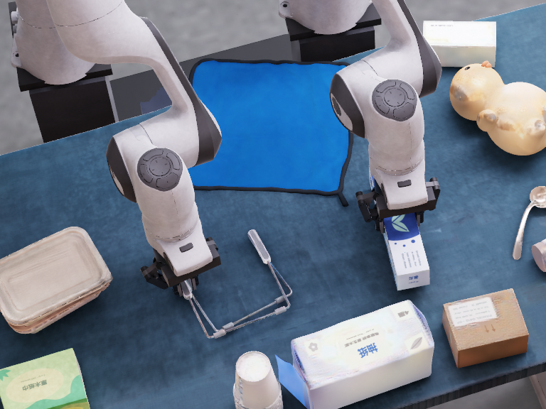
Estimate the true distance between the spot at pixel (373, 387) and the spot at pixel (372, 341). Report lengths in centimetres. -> 8
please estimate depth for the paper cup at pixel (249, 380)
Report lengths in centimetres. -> 273
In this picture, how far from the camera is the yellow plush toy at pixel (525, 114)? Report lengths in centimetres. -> 301
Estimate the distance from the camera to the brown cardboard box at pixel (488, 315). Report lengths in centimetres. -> 285
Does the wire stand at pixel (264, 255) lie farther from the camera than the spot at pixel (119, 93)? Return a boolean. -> False
